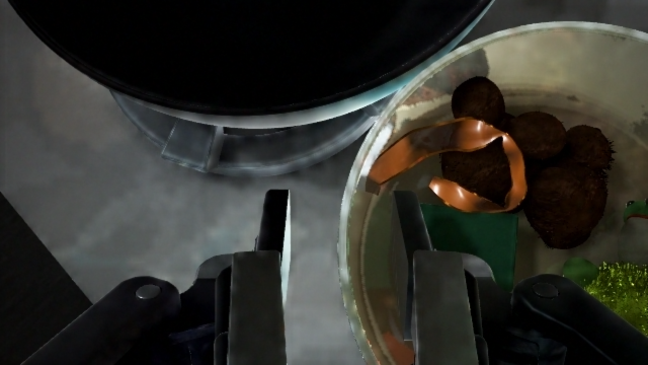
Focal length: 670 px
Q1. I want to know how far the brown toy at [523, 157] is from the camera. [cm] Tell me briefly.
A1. The brown toy at [523, 157] sits 20.3 centimeters from the camera.

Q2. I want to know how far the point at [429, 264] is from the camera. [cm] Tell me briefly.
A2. The point at [429, 264] sits 13.0 centimeters from the camera.

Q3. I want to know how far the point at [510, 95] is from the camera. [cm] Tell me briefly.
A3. The point at [510, 95] sits 22.9 centimeters from the camera.

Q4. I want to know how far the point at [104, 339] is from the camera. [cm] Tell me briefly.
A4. The point at [104, 339] sits 12.0 centimeters from the camera.

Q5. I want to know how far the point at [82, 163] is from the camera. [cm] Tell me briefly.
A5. The point at [82, 163] sits 27.6 centimeters from the camera.

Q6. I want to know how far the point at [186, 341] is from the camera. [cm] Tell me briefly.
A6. The point at [186, 341] sits 13.3 centimeters from the camera.

